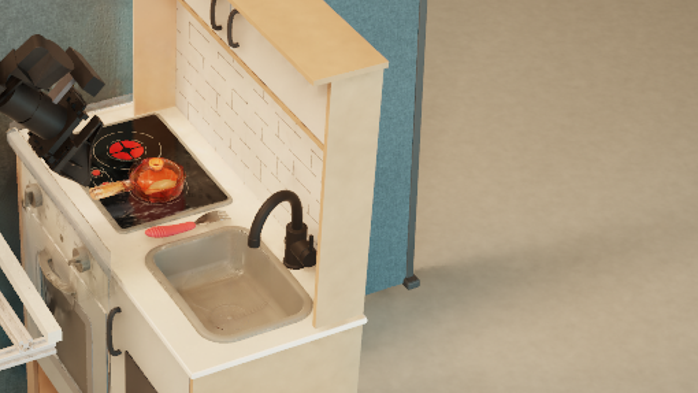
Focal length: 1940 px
Estimate how far from the lens the red handled fork located at column 159, row 232 is.
=> ~10 ft
Figure out whether the spot at pixel column 456, row 203 or the translucent cookware located at column 160, row 167 is nearer the camera.
=> the translucent cookware located at column 160, row 167
what's the real distance the red handled fork located at column 159, row 232 to the spot at pixel column 82, row 78
=> ~1 ft
How far is the amber clear pot located at column 126, row 184 away from the spot at pixel column 429, row 247?
=> ~4 ft
Report the depth value at the amber clear pot located at column 126, row 184.
=> ~10 ft
